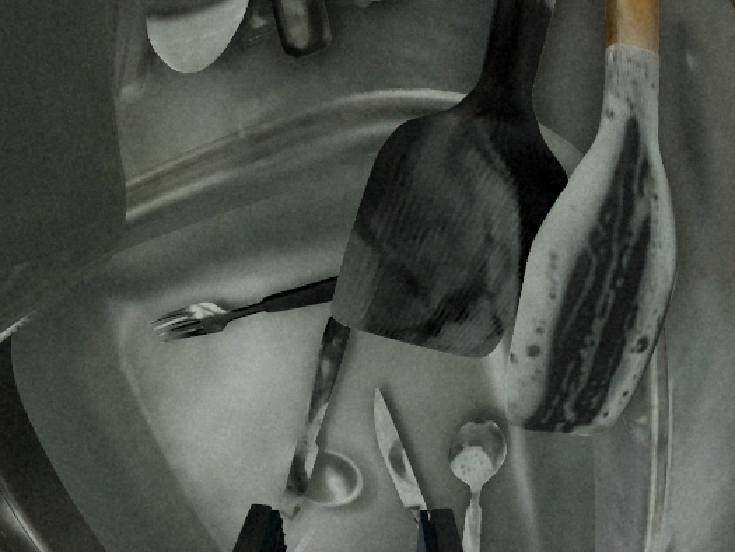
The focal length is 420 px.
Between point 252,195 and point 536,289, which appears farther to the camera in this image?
point 252,195

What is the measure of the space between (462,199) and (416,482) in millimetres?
240

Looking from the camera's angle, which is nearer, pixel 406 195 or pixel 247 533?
pixel 247 533

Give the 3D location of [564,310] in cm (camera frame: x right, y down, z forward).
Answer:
(6.0, 1.1, 11.7)

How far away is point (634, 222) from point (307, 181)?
118 mm

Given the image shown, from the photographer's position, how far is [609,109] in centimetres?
10.2

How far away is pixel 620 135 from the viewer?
102mm

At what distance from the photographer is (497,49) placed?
0.331ft

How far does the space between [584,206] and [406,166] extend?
54mm

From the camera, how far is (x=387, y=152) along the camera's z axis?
0.379 feet

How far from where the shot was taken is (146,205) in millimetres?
131

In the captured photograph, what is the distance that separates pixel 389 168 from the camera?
119 millimetres

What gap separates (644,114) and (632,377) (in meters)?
0.086

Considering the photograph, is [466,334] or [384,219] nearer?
[384,219]

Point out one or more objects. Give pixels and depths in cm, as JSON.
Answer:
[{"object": "black spatula", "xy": [430, 255], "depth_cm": 13.5}, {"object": "silver spoon", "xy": [188, 3], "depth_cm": 11.2}, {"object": "silver knife", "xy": [303, 454], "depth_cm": 28.6}, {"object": "cooking utensil", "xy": [594, 345], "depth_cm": 11.7}]

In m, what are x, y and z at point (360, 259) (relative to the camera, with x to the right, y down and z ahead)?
(-0.002, -0.005, 0.140)

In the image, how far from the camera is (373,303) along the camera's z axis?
0.151 meters

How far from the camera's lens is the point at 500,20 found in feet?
0.324
